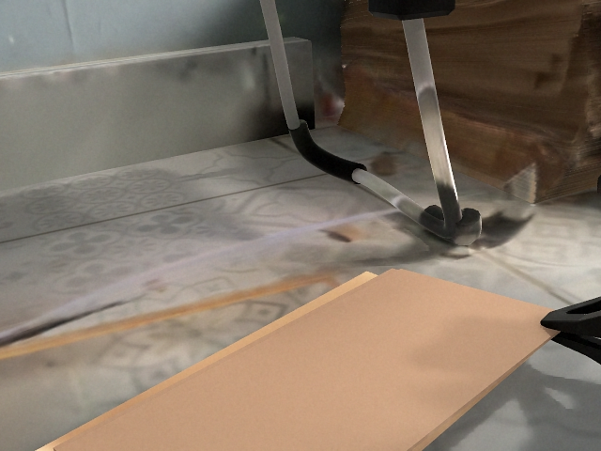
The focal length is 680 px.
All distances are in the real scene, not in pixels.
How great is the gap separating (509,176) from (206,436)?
0.47 meters

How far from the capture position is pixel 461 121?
75.9 cm

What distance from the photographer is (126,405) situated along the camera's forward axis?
0.38 m

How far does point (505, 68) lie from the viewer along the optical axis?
67.6cm

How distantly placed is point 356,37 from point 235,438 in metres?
0.65

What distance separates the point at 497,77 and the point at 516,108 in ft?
0.13

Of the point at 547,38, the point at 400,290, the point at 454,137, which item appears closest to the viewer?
the point at 400,290

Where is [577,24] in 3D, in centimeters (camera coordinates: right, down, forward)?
(23.7, -17.1, 57.8)

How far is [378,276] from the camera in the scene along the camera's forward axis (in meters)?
0.50

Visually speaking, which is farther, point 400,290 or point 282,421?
point 400,290

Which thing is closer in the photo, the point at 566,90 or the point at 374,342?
the point at 374,342

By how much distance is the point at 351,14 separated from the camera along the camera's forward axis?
2.863 ft

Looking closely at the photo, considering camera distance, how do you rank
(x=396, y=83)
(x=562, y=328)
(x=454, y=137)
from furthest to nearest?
(x=396, y=83) > (x=454, y=137) > (x=562, y=328)

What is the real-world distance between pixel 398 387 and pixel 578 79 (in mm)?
384

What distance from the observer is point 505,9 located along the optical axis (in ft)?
2.11

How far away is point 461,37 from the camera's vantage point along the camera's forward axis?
0.71 m

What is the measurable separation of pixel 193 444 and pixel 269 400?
0.05 metres

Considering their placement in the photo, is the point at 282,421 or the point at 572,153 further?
the point at 572,153

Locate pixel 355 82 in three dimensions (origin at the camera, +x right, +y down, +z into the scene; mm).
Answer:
(74, -192, 917)

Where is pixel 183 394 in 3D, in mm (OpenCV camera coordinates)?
(-64, 92, 376)

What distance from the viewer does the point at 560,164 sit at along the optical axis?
641mm

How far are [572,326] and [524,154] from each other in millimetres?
338

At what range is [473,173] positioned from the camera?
2.438ft
